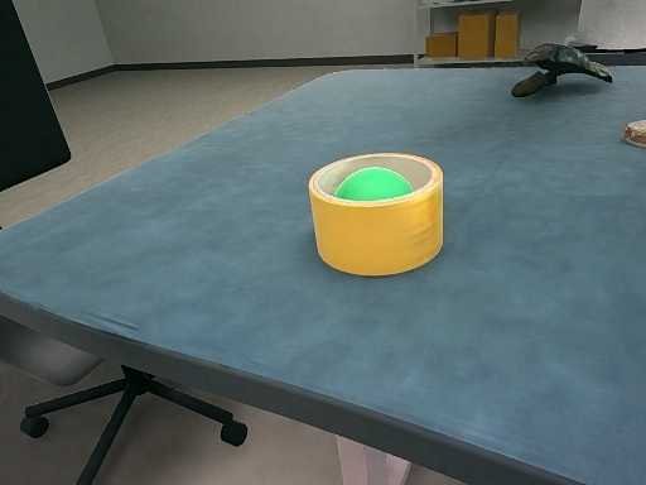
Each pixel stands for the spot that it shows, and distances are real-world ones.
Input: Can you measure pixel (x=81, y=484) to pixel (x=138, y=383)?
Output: Roughly 24.9 centimeters.
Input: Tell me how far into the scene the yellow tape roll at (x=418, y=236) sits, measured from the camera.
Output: Somewhere near 31.6 centimeters.
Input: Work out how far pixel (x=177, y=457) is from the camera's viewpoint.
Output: Close to 112.1 centimeters.
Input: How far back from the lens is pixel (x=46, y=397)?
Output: Roughly 134.2 centimeters.
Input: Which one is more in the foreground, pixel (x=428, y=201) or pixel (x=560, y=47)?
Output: Closer: pixel (x=428, y=201)
